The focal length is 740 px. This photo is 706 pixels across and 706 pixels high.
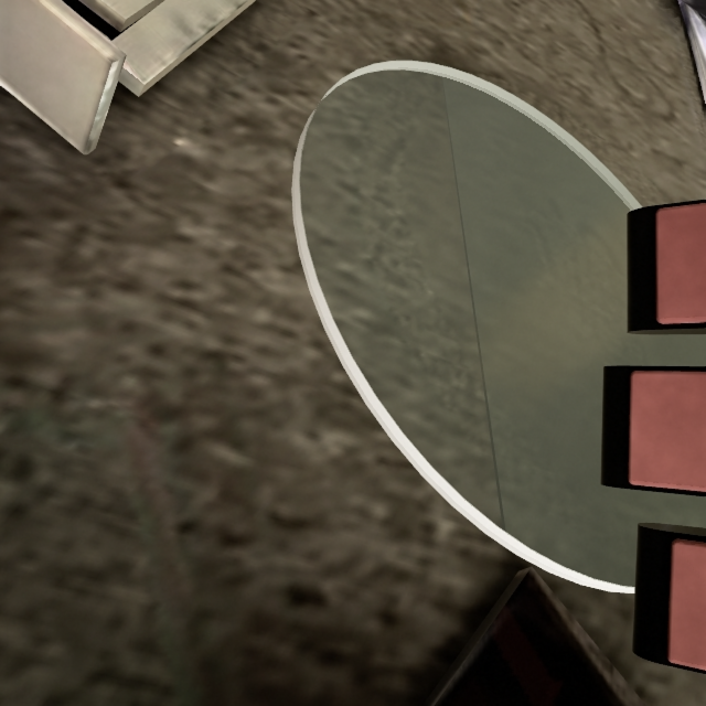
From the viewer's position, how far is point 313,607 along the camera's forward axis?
129 mm

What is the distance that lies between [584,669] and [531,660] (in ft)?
0.048

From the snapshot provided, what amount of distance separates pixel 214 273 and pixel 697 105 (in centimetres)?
33.9

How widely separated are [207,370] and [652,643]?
0.103 metres

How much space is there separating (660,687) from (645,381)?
0.072 m

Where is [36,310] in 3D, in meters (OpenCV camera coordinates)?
(-0.054, -0.007, 0.126)

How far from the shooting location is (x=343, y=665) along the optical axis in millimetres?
127

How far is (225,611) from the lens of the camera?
4.72 inches

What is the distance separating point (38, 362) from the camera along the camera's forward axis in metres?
0.122

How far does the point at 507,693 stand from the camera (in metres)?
0.138

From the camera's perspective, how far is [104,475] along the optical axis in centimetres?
11.9

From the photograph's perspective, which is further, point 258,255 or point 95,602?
point 258,255

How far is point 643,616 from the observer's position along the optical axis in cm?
15.0

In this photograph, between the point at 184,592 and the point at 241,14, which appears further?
the point at 241,14

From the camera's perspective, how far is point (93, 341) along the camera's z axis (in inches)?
5.09

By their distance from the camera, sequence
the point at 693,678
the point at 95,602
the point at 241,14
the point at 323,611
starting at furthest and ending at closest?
the point at 241,14 → the point at 693,678 → the point at 323,611 → the point at 95,602

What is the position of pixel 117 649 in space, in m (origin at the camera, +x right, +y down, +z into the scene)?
(-0.034, 0.043, 0.108)

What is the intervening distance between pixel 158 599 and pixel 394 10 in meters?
0.210

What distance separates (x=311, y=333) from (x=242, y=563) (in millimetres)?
53

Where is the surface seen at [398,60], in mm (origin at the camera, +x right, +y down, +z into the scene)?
(15, -93, 236)

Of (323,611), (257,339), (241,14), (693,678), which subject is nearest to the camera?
(323,611)

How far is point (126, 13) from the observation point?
0.518ft

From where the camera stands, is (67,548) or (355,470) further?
(355,470)
